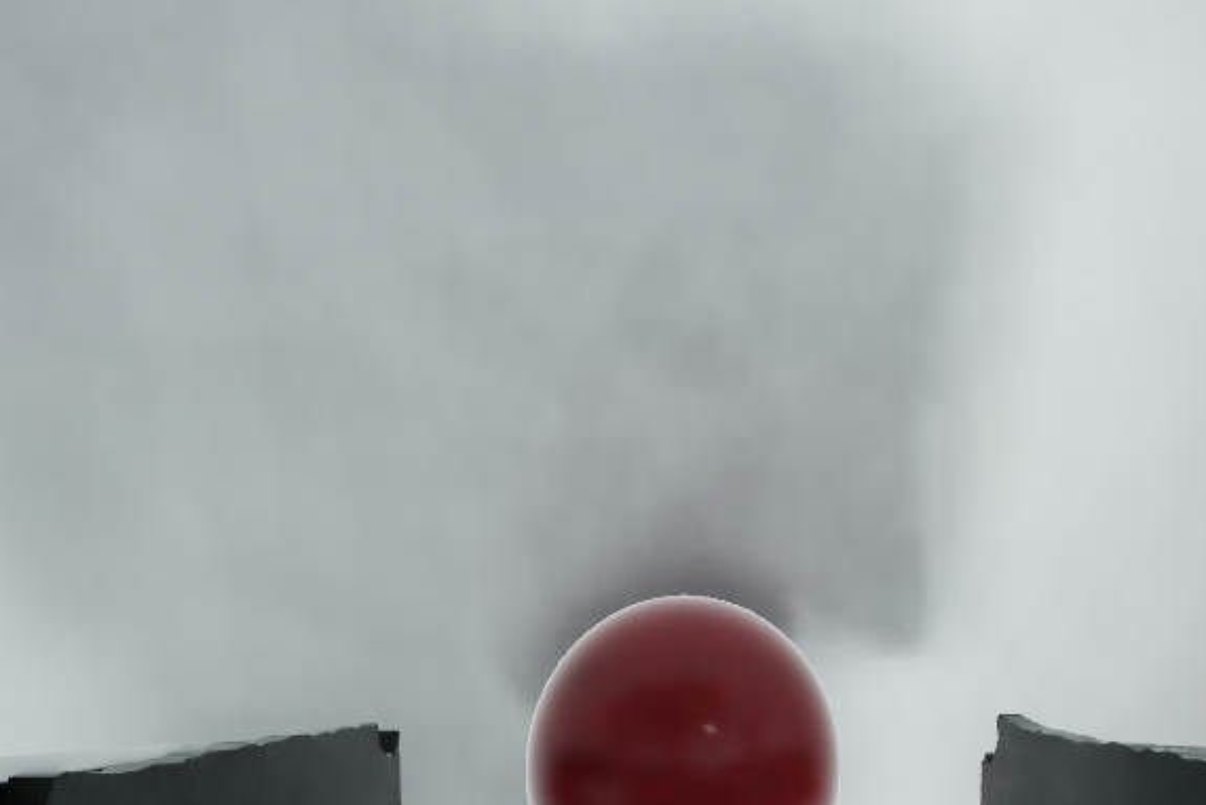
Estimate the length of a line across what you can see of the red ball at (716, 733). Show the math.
Physical size ≈ 3.4 cm
Endpoints: (528, 733), (837, 733)
Size in the image = 837 − 528 = 309 px
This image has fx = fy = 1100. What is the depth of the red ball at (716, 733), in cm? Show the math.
Depth = focal length × physical size / size in the image = 1100 × 3.4 / 309 = 12.1 cm
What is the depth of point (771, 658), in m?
0.12
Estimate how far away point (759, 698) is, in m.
0.11
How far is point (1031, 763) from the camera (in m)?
0.10
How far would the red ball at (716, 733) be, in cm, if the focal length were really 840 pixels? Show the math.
Depth = focal length × physical size / size in the image = 840 × 3.4 / 309 = 9.2 cm
